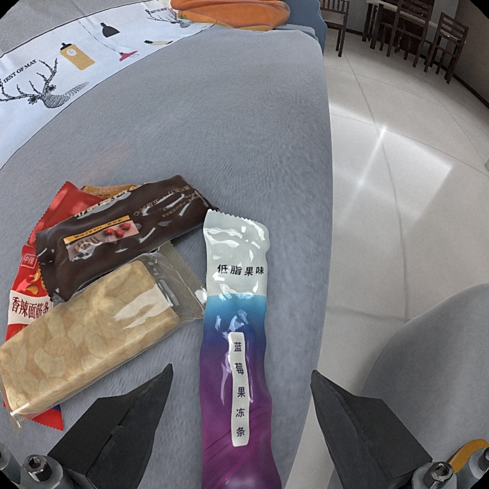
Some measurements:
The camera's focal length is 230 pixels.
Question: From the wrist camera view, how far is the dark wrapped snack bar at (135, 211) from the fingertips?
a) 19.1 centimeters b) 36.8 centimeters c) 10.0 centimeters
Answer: c)

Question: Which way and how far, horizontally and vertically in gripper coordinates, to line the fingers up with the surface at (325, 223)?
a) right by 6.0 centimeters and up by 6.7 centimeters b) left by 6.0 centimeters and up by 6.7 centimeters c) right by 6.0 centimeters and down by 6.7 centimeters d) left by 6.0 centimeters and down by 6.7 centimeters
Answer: a)

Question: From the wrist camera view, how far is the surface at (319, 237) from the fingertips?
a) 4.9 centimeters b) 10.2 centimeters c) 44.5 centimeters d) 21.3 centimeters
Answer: b)

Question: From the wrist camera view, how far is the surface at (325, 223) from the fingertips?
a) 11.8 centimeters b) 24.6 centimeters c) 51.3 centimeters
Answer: a)

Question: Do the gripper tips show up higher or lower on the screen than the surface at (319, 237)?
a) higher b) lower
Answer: b)

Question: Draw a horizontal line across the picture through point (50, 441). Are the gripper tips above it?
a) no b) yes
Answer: b)

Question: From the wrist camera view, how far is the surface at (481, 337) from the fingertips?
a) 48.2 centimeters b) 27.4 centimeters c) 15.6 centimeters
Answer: b)

